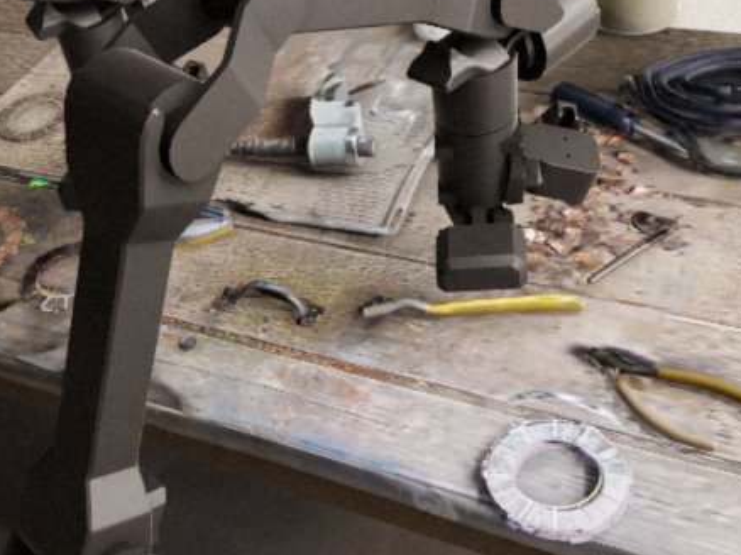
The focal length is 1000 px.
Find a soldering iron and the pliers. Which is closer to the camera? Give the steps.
Soldering iron: pixel (609, 117), depth ≈ 94.9 cm
Pliers: pixel (631, 401), depth ≈ 73.5 cm
Depths: 73.5 < 94.9
Answer: pliers
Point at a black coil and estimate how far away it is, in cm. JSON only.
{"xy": [735, 73], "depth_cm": 97.3}
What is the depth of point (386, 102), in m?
1.064
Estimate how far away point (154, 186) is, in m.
0.486
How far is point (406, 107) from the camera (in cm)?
105.1
